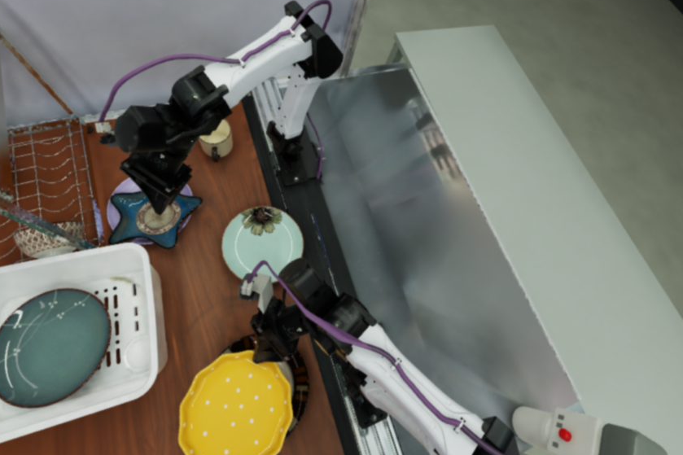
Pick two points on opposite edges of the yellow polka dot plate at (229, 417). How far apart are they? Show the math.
Physical size ≈ 19.2 cm
Opposite edges: (187, 392), (283, 442)
Size in the image = √((283 - 187)² + (442 - 392)²) = 108 px
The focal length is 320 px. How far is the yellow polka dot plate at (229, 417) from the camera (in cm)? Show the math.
Distance = focal length · physical size / size in the image = 320 · 19.2 / 108 = 56.9 cm
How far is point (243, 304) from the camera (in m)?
0.79
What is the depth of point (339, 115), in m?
1.05
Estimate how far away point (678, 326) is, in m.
1.02
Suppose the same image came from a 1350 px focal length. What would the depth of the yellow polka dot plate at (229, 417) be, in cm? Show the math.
Distance = focal length · physical size / size in the image = 1350 · 19.2 / 108 = 240.0 cm
